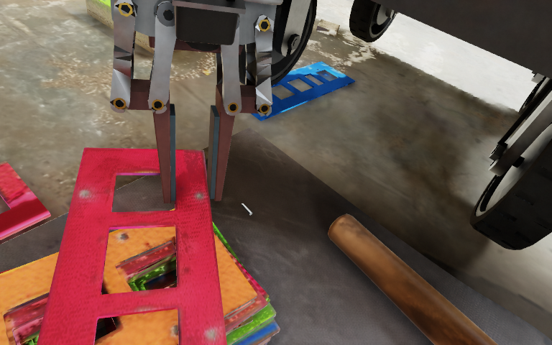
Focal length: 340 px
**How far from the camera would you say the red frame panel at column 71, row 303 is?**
Around 6.5 in

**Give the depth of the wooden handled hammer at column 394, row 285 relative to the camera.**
Around 9.9 in

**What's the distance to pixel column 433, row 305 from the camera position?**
Around 9.4 in

